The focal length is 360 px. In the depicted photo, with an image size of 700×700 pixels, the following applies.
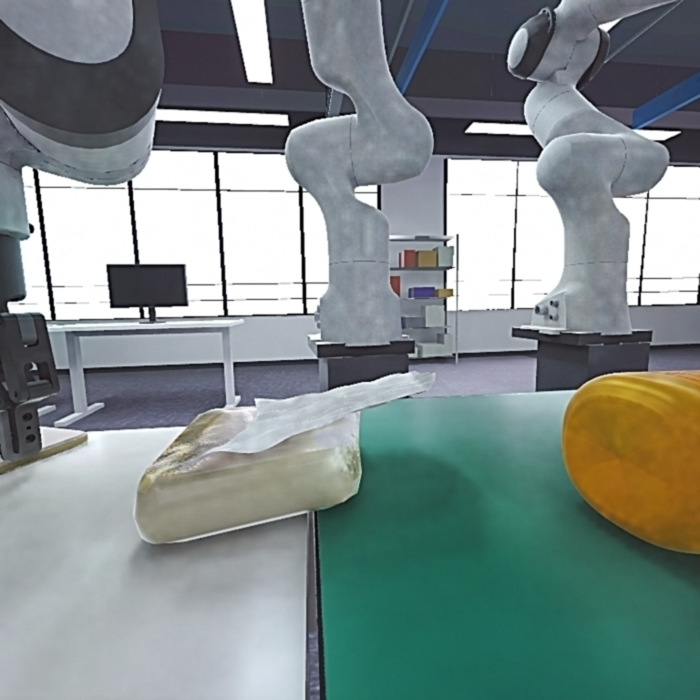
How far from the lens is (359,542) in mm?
172

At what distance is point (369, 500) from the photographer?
0.684ft

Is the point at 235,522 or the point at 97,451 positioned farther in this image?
the point at 97,451

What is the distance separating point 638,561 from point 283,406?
0.21 m

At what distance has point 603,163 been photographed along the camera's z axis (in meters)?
0.66

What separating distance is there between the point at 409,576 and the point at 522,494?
0.10 m

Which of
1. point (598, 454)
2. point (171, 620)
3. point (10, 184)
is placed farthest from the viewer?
point (10, 184)

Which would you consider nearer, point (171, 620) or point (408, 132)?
point (171, 620)

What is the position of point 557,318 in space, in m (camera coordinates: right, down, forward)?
(0.439, -0.067, 0.761)

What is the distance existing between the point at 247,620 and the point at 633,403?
0.18 meters

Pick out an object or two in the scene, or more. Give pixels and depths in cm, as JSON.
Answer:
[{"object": "tissue", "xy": [293, 421], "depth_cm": 22.7}]

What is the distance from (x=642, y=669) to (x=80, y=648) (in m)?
0.18

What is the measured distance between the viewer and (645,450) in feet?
0.51

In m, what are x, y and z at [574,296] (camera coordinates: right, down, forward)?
(0.450, -0.107, 0.720)

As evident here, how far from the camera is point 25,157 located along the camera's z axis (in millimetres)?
270

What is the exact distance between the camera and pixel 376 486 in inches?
8.86

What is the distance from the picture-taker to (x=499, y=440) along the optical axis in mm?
295

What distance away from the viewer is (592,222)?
69.2 centimetres
